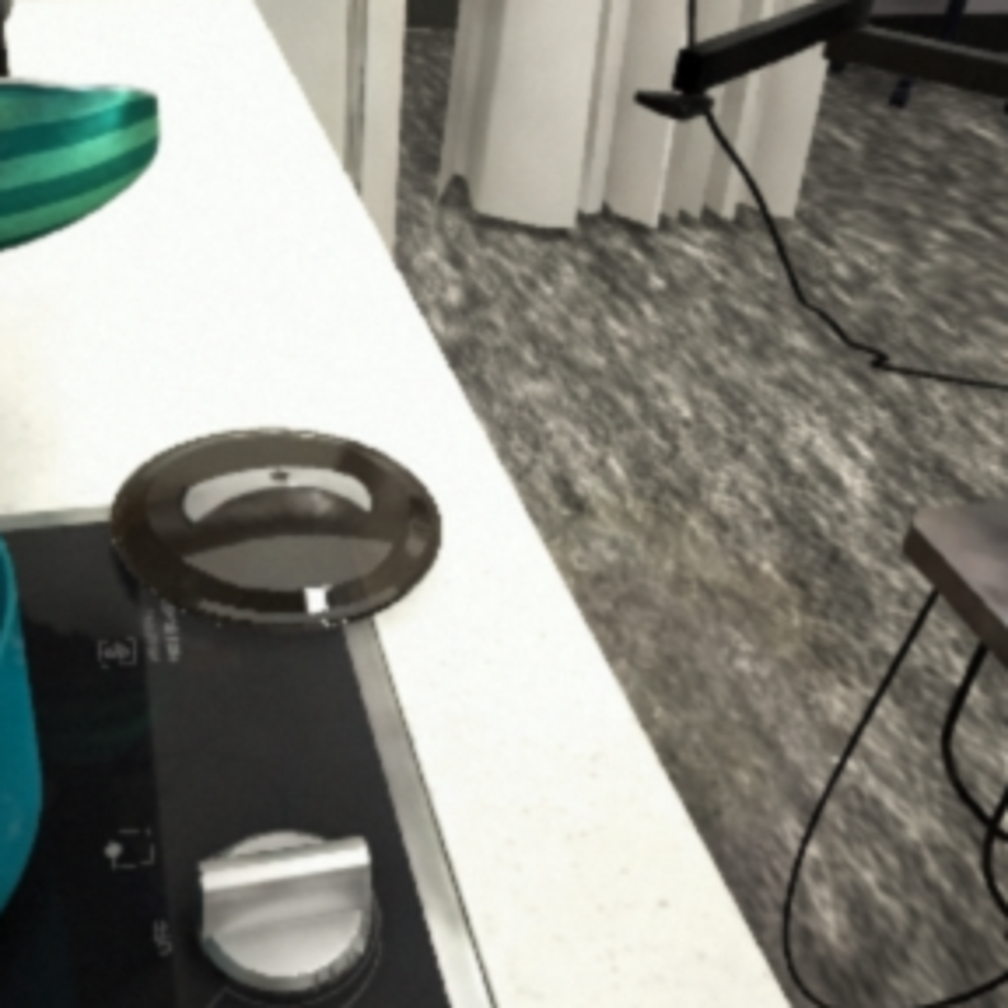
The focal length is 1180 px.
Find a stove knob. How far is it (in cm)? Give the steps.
Pixel: (257, 936)
Edges: (196, 915), (370, 915)
Size in pixels = 370 - 196 = 174 px
Actual size ~ 4.1 cm
Depth = focal length * actual size / size in pixels = 1180 * 4.1 / 174 = 27.8 cm
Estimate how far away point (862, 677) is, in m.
1.574
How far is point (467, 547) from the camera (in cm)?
40.4
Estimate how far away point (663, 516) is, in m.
1.850
